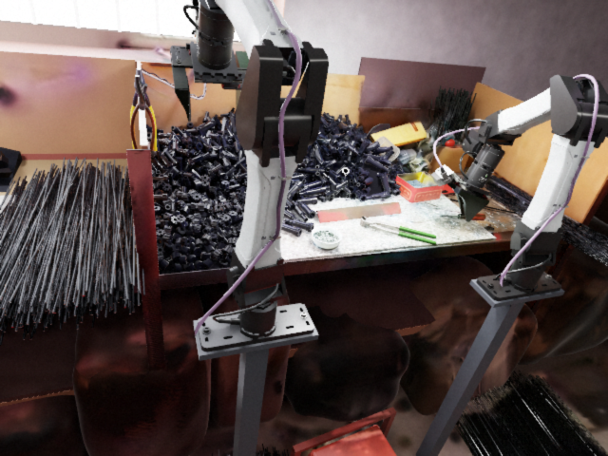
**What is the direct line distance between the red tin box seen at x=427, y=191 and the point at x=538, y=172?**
41 centimeters.

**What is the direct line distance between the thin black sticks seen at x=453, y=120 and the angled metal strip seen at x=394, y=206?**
58 centimeters.

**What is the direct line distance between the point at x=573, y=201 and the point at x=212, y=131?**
111 centimeters.

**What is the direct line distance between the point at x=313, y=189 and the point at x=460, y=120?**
75 centimeters.

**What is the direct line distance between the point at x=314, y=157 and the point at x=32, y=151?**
83 centimeters.

